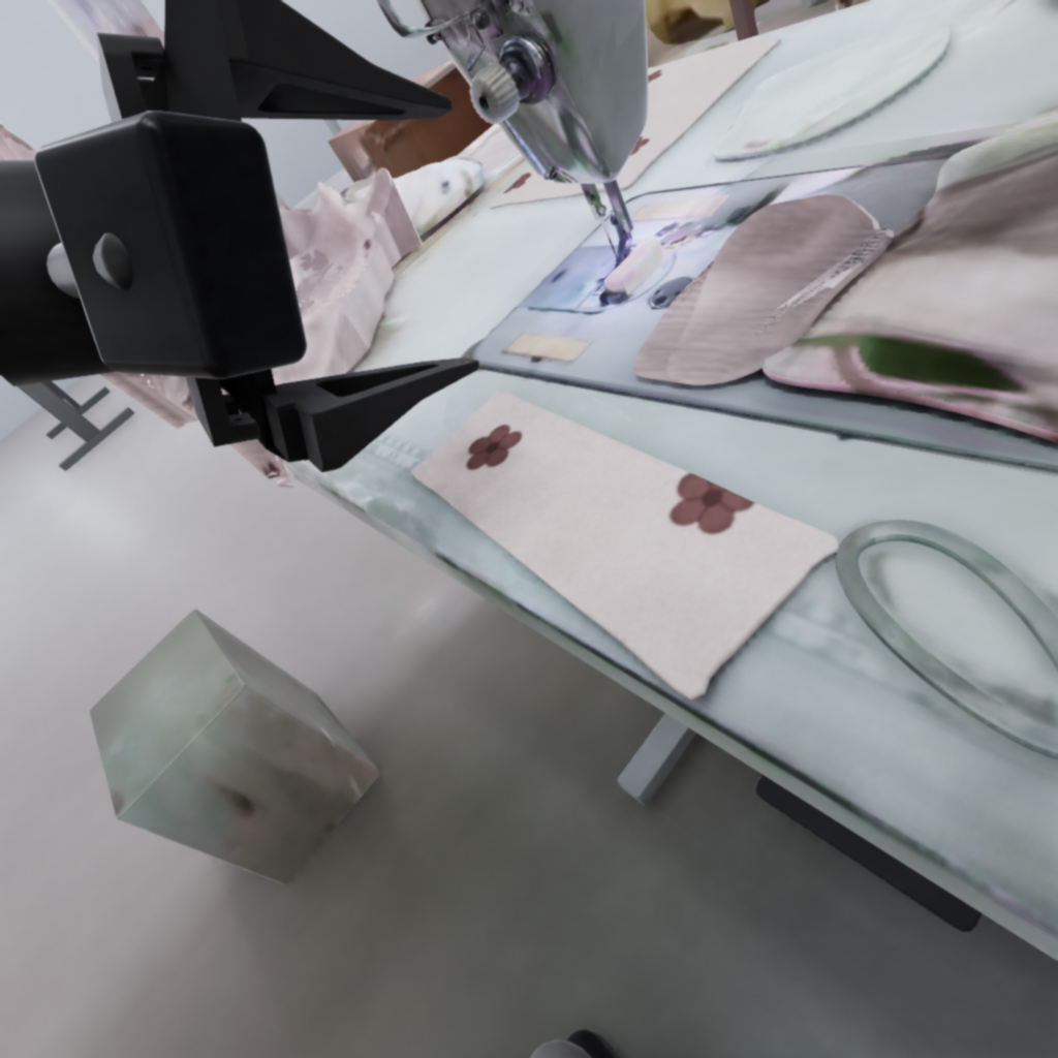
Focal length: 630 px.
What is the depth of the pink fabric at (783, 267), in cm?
25.9
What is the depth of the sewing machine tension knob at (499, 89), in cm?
24.4
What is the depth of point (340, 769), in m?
1.149
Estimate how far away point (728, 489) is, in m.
0.225
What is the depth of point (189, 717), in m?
0.999
